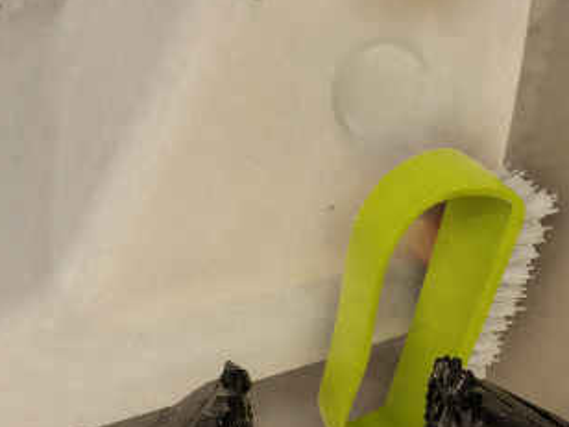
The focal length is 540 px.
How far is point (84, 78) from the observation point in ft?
0.58

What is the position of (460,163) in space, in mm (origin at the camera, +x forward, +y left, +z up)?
(118, -40, 12)

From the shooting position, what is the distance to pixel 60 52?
0.730ft

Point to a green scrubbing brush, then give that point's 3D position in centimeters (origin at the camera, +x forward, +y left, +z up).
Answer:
(468, 292), at (12.9, -4.6, -1.9)

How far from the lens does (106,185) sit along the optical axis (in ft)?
0.42

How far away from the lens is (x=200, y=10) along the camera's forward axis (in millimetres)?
109

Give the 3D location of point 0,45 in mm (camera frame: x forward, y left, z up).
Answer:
(259, 152, 97)

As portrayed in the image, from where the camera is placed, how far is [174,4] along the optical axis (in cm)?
12.0

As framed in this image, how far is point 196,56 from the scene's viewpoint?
0.361ft

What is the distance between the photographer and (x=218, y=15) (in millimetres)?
107

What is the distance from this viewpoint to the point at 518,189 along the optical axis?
0.413 feet
